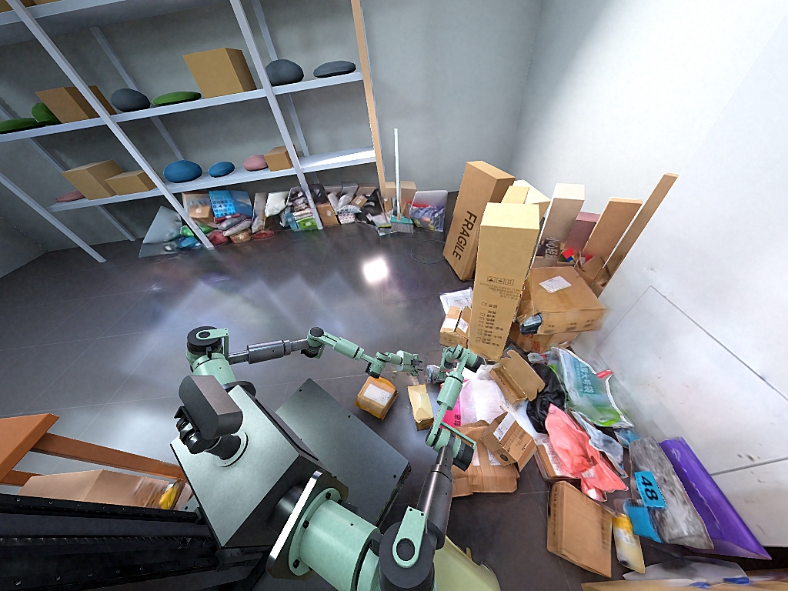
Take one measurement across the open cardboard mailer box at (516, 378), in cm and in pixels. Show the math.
Actual span ≈ 19.2 cm
Edge pixels: (502, 392), (530, 366)
Span in pixels = √((530 − 502)² + (392 − 366)²) = 38 px
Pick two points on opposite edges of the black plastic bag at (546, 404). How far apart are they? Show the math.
Actual span ≈ 30.5 cm
Edge pixels: (543, 433), (550, 367)
Span in pixels = √((550 − 543)² + (433 − 367)²) = 66 px
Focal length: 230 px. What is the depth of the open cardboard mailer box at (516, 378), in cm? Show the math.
Distance = focal length × actual span ÷ span in pixels = 230 × 19.2 ÷ 38 = 116.2 cm
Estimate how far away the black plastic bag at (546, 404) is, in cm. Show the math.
Distance = focal length × actual span ÷ span in pixels = 230 × 30.5 ÷ 66 = 106.3 cm
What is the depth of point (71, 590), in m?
0.300
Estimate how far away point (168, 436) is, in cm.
128.4
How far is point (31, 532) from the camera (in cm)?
33.6
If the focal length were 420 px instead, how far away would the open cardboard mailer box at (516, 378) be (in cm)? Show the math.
Distance = focal length × actual span ÷ span in pixels = 420 × 19.2 ÷ 38 = 212.2 cm
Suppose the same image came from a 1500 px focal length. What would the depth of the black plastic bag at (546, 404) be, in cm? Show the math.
Distance = focal length × actual span ÷ span in pixels = 1500 × 30.5 ÷ 66 = 693.2 cm
